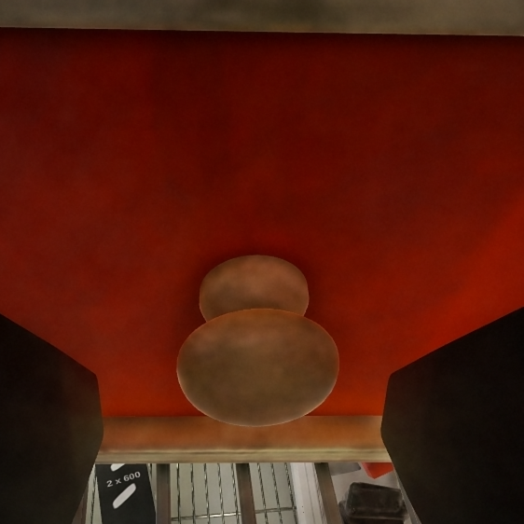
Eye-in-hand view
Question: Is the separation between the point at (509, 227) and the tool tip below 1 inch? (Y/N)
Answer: N.

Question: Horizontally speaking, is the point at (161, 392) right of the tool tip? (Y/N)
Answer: N.

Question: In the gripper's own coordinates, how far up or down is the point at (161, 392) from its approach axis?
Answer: You'd move 0.017 m down.

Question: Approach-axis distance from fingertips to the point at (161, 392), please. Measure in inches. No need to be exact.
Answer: Something like 1 inch.

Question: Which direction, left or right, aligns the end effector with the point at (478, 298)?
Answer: I'm going with right.

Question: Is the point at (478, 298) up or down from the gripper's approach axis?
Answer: It's up in the gripper's frame.

